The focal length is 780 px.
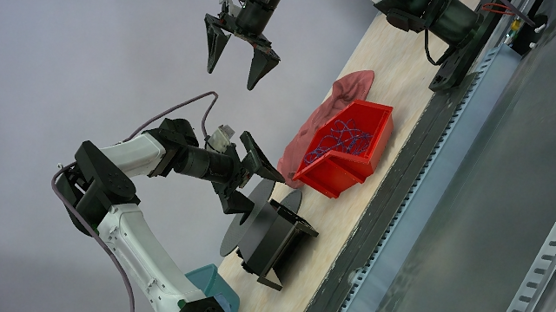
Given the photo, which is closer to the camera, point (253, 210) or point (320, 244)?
point (320, 244)

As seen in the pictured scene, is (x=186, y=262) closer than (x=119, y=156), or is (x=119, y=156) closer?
(x=119, y=156)

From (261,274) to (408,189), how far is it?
1.041 feet

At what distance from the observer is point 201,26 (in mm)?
1899

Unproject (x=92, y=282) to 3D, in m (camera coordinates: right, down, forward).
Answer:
(-0.432, 0.295, 1.814)

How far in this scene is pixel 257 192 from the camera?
162.0 cm

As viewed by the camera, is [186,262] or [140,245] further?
[186,262]

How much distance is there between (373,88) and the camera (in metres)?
1.580

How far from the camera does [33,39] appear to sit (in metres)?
1.800

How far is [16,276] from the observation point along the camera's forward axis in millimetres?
1773

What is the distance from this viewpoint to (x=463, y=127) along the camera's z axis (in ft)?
3.609

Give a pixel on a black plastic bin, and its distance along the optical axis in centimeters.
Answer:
[259,238], 132.5 centimeters

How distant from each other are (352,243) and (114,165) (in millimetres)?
389

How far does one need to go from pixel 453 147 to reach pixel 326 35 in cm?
93.9

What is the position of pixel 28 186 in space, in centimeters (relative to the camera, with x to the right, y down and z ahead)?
(-57.3, 7.1, 178.6)

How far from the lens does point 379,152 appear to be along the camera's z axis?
1.267 m

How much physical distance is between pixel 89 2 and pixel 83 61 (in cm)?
14.1

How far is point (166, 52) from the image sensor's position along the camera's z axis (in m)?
1.875
